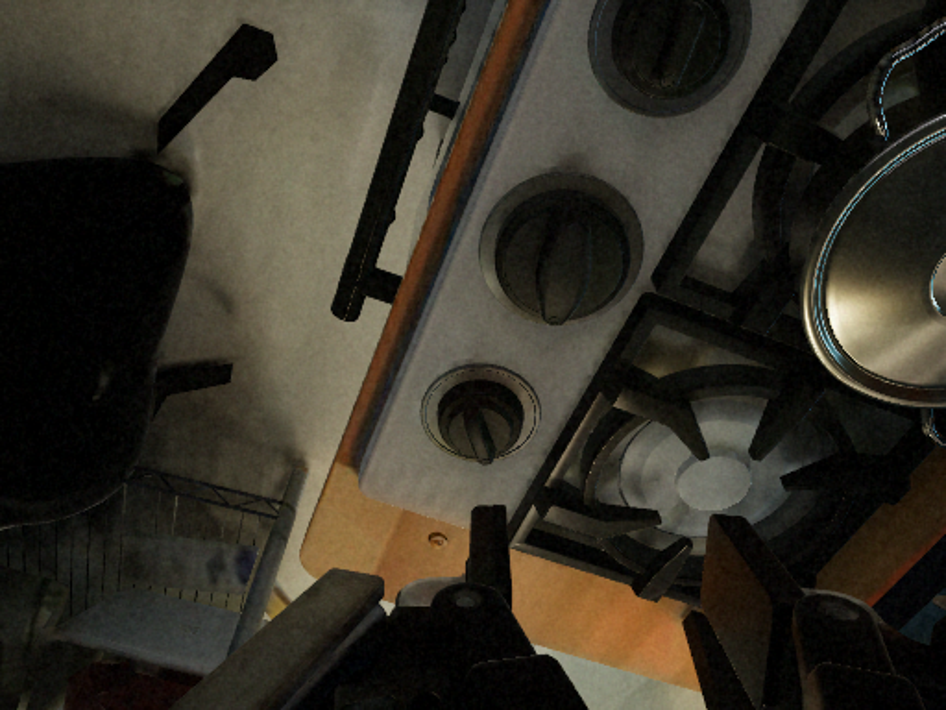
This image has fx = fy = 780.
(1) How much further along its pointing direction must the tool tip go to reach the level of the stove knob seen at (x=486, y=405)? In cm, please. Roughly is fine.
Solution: 14 cm
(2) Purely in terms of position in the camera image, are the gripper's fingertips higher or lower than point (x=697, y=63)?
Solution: lower
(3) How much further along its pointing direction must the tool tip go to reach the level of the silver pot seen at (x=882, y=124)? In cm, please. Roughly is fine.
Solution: 6 cm
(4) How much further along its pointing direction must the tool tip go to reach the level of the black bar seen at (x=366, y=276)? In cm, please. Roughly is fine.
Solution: 22 cm
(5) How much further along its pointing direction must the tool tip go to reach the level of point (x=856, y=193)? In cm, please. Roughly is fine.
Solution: 6 cm
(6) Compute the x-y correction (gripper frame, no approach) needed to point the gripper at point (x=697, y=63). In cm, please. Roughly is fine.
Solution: right by 4 cm, up by 11 cm
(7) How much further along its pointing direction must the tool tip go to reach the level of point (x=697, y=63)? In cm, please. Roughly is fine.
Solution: 10 cm
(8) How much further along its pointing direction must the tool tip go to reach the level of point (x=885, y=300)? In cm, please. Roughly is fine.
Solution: 7 cm
